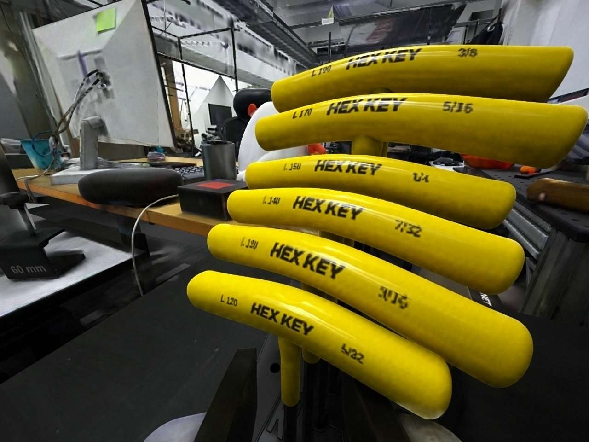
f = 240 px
What's the left-right separation from the fingertips to the point at [402, 133]?
A. right by 4 centimeters B. left by 4 centimeters
-> A. right by 4 centimeters
Where's the point at [57, 398] relative to you, gripper frame, all three ways?
A. right by 17 centimeters, up by 7 centimeters and forward by 8 centimeters B. left by 17 centimeters, down by 7 centimeters and forward by 8 centimeters C. right by 17 centimeters, down by 7 centimeters and forward by 8 centimeters D. left by 17 centimeters, up by 7 centimeters and forward by 8 centimeters
-> B. left by 17 centimeters, down by 7 centimeters and forward by 8 centimeters
Tell me whether the hand should shift up or down, as the wrist camera sees it, to point at the point at [402, 133].
A. down B. up
-> B. up
How far are the tips of the gripper jaws from the point at [209, 364]?
A. 15 centimeters B. 32 centimeters C. 10 centimeters D. 21 centimeters
-> A. 15 centimeters
What distance separates the point at [402, 133] from the camera?
A. 3 centimeters B. 5 centimeters C. 6 centimeters D. 9 centimeters
-> D. 9 centimeters
